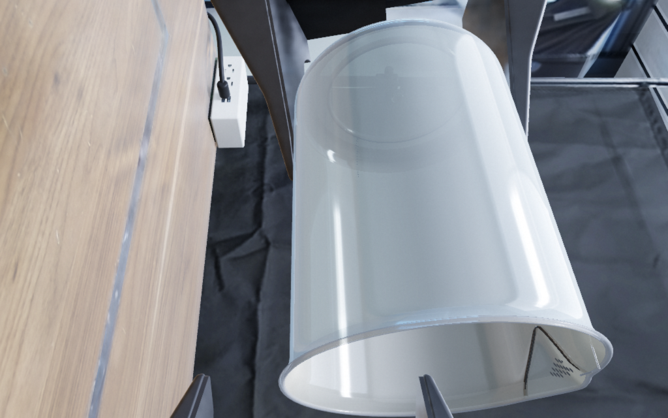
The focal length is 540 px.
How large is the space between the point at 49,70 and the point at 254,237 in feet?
1.79

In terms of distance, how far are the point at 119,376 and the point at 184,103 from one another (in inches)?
14.22

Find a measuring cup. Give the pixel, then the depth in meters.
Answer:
(497, 321), 0.096 meters

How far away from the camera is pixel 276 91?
16.9 cm

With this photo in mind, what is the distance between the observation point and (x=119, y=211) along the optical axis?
1.467 feet

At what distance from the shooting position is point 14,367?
0.953ft

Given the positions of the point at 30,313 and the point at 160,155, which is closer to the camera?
the point at 30,313

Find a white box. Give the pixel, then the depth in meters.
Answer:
[229,122], 0.812 meters

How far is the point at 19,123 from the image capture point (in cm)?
30.5

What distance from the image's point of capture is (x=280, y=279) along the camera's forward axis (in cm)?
83.7

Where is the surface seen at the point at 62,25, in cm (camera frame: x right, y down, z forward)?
(-18.2, -12.3, 35.9)

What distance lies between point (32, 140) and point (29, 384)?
141mm

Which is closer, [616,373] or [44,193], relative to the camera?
[44,193]

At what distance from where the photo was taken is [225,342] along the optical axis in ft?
2.56

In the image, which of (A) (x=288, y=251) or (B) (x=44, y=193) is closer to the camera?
(B) (x=44, y=193)

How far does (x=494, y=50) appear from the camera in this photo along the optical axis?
0.18 meters

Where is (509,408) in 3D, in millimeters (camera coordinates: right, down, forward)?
(266, 301, 810)

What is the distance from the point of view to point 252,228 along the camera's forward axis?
2.876 feet

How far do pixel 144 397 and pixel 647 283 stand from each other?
80.5 cm
